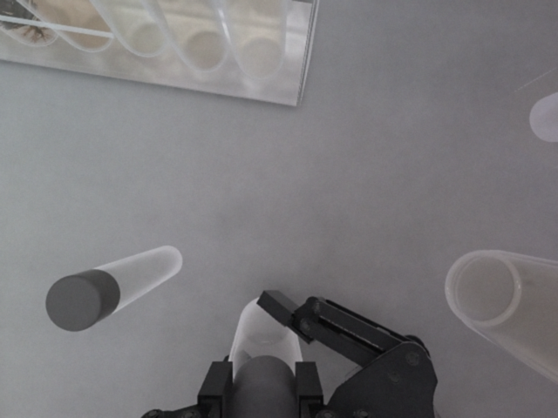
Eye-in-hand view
Does the spot at pixel (148, 342) appear closer to the camera than the clear vial at (163, 259) in this picture? -> nope
Can you measure the clear vial at (163, 259) to the spot at pixel (488, 357)? Give it in centimeters. A rough figure will do. -> 22
Where along the depth axis is the spot at pixel (488, 357), counting from the camera? Give it in centimeters. A rough figure will do. -> 18
So how far away from us is the spot at pixel (45, 158) in this picture? Give it in centimeters. A rough figure will do. -> 18
